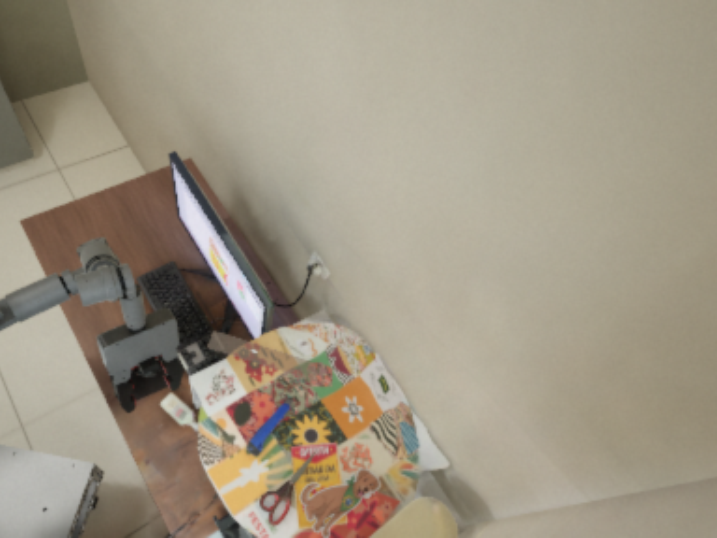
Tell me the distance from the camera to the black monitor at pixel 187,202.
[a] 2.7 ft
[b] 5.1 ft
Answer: [b] 5.1 ft
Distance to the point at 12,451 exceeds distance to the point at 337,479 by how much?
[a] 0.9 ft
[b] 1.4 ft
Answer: [b] 1.4 ft
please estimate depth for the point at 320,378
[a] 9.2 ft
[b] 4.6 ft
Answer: [b] 4.6 ft
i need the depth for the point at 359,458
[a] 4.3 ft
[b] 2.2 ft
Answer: [a] 4.3 ft
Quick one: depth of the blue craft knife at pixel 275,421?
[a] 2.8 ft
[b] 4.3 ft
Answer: [b] 4.3 ft
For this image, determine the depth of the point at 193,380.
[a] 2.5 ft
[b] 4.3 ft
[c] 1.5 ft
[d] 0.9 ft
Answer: [b] 4.3 ft
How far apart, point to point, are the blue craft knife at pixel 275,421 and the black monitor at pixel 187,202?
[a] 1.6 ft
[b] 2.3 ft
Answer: [b] 2.3 ft
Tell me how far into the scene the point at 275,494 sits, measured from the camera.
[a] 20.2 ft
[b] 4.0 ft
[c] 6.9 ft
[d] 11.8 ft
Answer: [b] 4.0 ft
